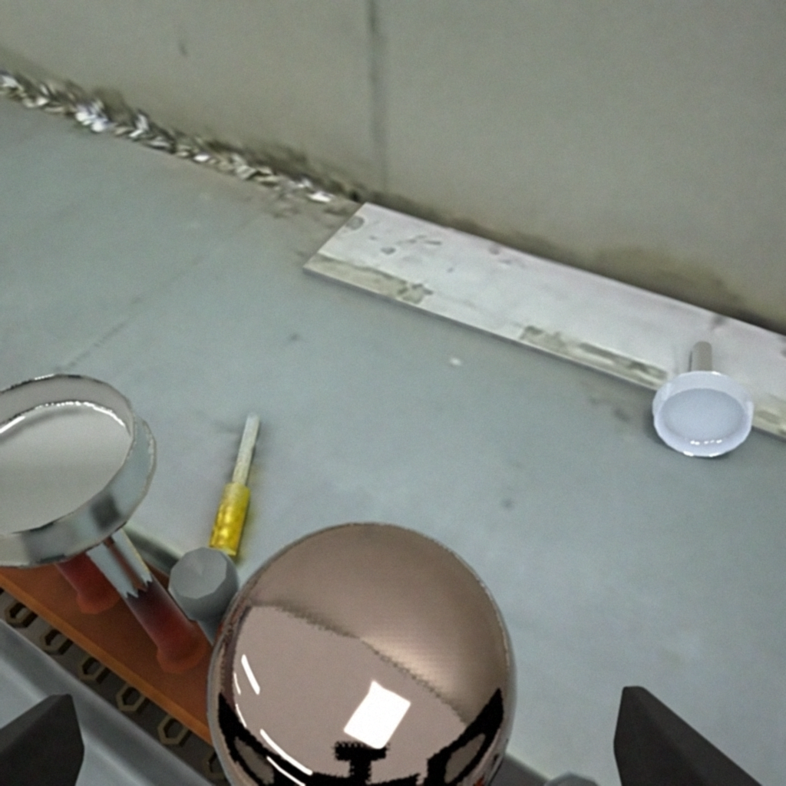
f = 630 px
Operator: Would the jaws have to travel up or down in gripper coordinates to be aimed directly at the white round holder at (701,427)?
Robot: Down
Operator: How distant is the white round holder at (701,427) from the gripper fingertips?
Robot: Roughly 34.3 cm
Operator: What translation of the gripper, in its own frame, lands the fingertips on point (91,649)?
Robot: 12.8 cm left, then 12.4 cm down, then 14.6 cm forward
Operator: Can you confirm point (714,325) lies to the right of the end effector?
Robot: Yep
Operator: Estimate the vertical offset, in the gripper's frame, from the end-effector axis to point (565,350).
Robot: 4.5 cm down
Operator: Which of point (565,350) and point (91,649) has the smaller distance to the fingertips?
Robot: Point (91,649)
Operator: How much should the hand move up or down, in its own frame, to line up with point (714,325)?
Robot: 3.3 cm down
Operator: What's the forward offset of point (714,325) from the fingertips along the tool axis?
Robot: Roughly 36.5 cm
